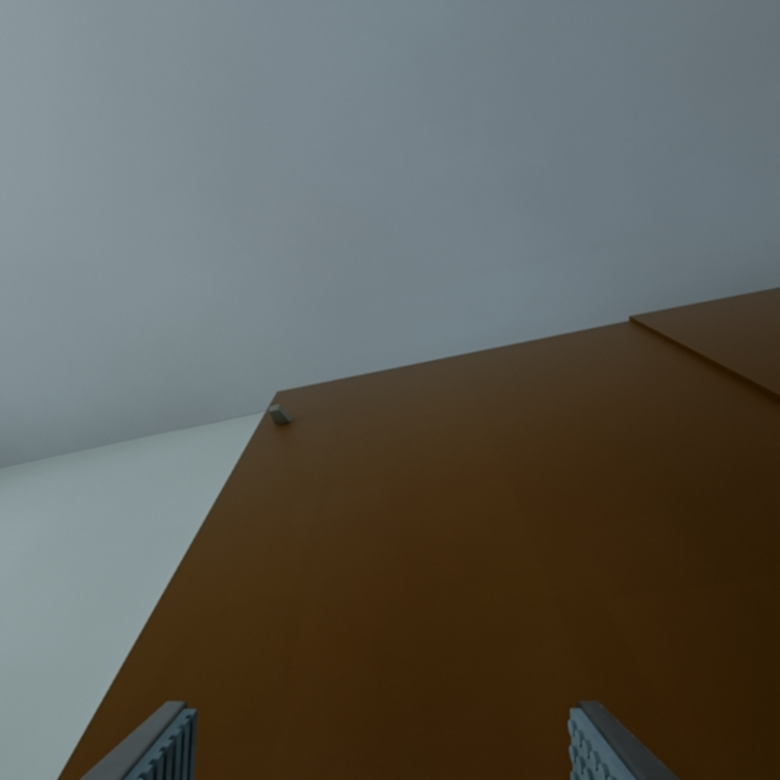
(1) If you want to line up with pixel [220, 779], is it a left or a right move?
(A) right (B) left
Solution: (B)
(2) how much do we translate the arm in the plane at right angles to the fingers to target pixel [571, 481]
(A) left: 123 mm and up: 55 mm (B) right: 123 mm and up: 55 mm (C) right: 123 mm and down: 55 mm (D) left: 123 mm and down: 55 mm
Solution: (B)
(3) What two moves in the plane at right angles to the fingers would put the TCP in line with pixel [434, 401]?
(A) left: 47 mm and down: 128 mm (B) left: 47 mm and up: 128 mm (C) right: 47 mm and up: 128 mm (D) right: 47 mm and down: 128 mm
Solution: (C)
(4) How far in the gripper's pointing direction does pixel [220, 779] lie beyond the fingertips?
(A) 89 mm (B) 131 mm (C) 61 mm
Solution: (A)
